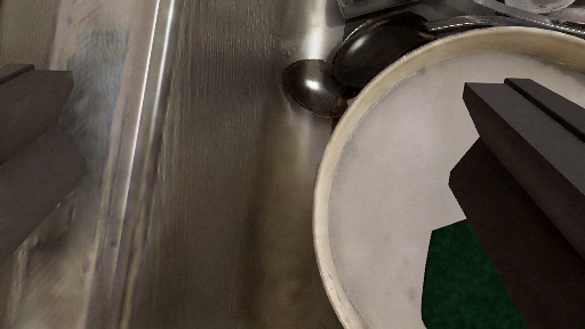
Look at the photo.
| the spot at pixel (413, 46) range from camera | 29.6 cm |
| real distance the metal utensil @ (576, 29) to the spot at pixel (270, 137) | 17.7 cm |
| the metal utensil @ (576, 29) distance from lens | 28.1 cm |
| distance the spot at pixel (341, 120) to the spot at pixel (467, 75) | 6.5 cm |
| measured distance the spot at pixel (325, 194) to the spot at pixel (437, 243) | 5.5 cm |
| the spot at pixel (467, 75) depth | 23.4 cm |
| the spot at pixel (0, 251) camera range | 7.5 cm |
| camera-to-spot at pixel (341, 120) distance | 21.9 cm |
